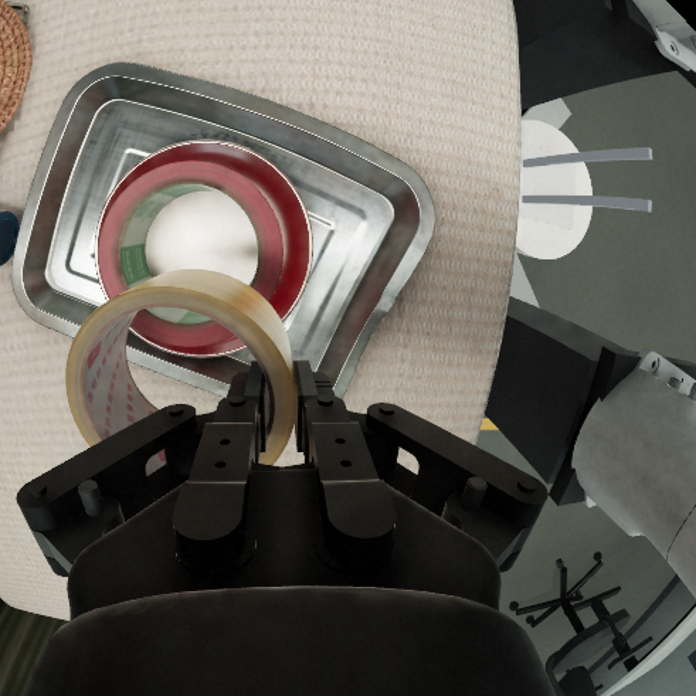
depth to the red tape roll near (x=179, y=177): 168 millimeters
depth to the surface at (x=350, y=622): 23 millimeters
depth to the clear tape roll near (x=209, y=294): 121 millimeters
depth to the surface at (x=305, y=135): 204 millimeters
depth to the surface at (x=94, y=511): 66 millimeters
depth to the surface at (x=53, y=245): 199 millimeters
